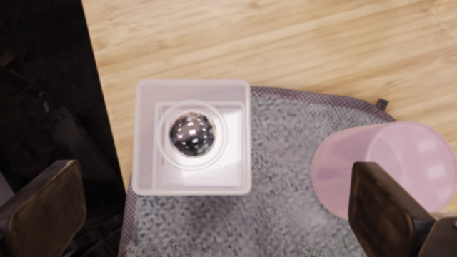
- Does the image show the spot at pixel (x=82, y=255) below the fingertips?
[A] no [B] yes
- B
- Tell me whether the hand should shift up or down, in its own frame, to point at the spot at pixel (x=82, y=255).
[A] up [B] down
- B
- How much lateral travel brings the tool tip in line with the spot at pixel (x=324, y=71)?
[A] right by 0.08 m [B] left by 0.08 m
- A
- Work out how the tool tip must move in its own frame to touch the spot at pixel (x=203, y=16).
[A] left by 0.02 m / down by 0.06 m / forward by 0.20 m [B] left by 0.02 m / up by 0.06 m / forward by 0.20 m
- B
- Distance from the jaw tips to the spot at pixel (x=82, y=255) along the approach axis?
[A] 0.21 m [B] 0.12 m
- A
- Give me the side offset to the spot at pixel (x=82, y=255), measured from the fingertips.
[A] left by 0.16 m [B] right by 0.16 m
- A
